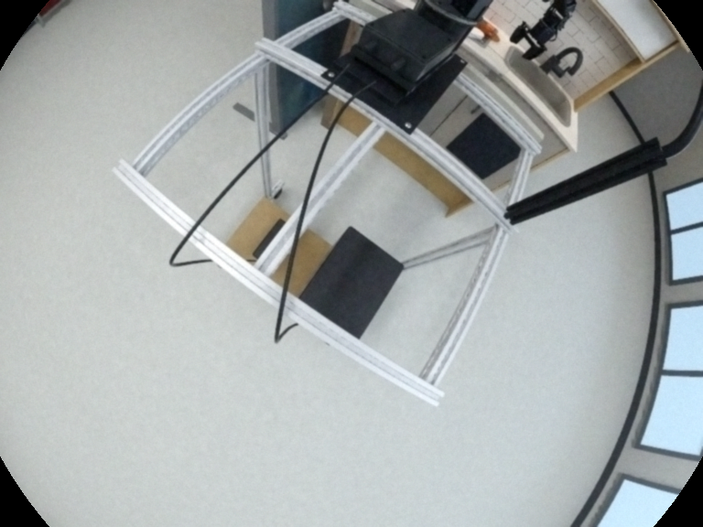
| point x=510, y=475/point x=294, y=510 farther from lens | point x=510, y=475 |
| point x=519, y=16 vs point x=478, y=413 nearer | point x=519, y=16 |
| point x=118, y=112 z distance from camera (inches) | 31.8 |
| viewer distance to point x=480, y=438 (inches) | 39.1 |
